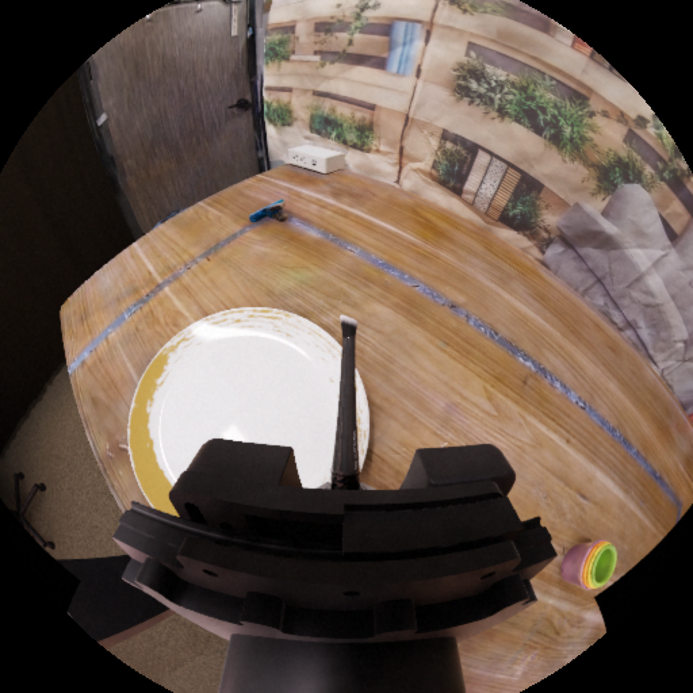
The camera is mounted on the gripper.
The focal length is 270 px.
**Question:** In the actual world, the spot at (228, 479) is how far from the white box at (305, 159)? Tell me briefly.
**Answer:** Estimated: 71.7 cm.

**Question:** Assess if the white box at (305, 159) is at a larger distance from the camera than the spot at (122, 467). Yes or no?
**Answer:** Yes.

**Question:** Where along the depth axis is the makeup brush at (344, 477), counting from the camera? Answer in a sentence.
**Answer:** Its depth is about 13.2 cm.

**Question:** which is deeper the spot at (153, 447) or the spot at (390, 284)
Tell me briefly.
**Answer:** The spot at (390, 284), I'd say.

